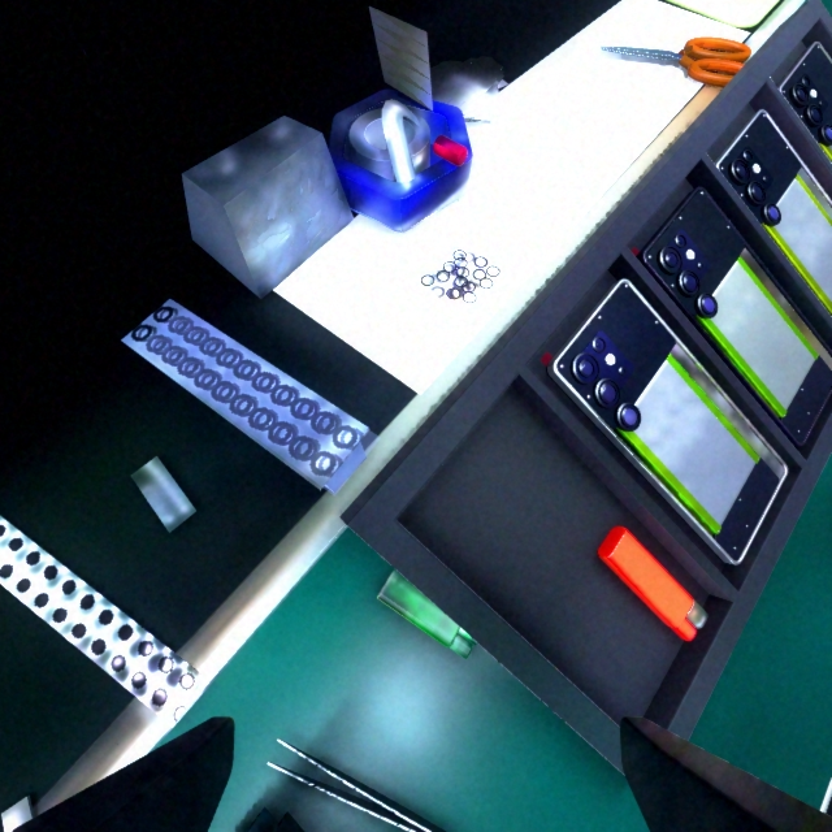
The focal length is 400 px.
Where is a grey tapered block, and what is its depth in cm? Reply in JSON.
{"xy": [234, 204], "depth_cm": 25.4}
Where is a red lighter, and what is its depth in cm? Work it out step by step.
Position in the image: (655, 593)
Endpoints: (605, 535), (696, 629)
Size in pixels = sqrt((696 - 605)^2 + (629 - 535)^2) = 131 px
True size: about 7.5 cm
Distance = focal length * true size / size in pixels = 400 * 7.5 / 131 = 22.9 cm
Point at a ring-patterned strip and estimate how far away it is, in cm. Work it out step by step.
Position in the image: (295, 417)
Endpoints: (236, 423), (276, 369)
Size in pixels = sqrt((276 - 236)^2 + (423 - 369)^2) = 67 px
True size: about 4.0 cm
Distance = focal length * true size / size in pixels = 400 * 4.0 / 67 = 23.9 cm
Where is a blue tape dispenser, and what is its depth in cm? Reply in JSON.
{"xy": [416, 164], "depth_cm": 35.3}
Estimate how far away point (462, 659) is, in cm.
24.2
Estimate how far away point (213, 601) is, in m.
0.247
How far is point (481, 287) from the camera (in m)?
0.332
